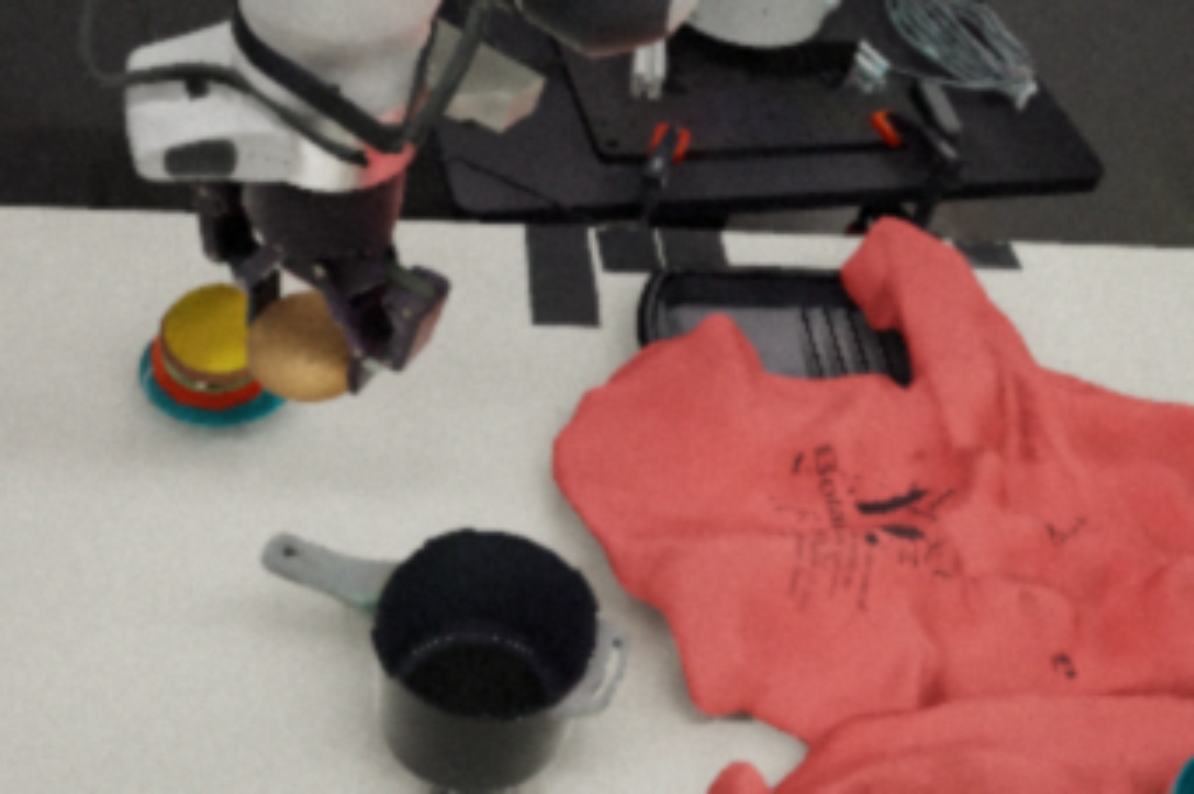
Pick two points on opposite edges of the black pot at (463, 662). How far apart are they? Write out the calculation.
True size ≈ 11.4 cm
Edge pixels: (375, 677), (556, 553)
Apparent size = sqrt((556 - 375)^2 + (677 - 553)^2) = 219 px
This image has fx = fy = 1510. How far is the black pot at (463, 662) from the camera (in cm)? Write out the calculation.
Depth = focal length * true size / apparent size = 1510 * 11.4 / 219 = 78.6 cm
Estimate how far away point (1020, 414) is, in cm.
103.1
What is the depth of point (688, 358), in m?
0.990
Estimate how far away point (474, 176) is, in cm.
121.2
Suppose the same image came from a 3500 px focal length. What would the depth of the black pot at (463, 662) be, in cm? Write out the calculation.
Depth = focal length * true size / apparent size = 3500 * 11.4 / 219 = 182.2 cm
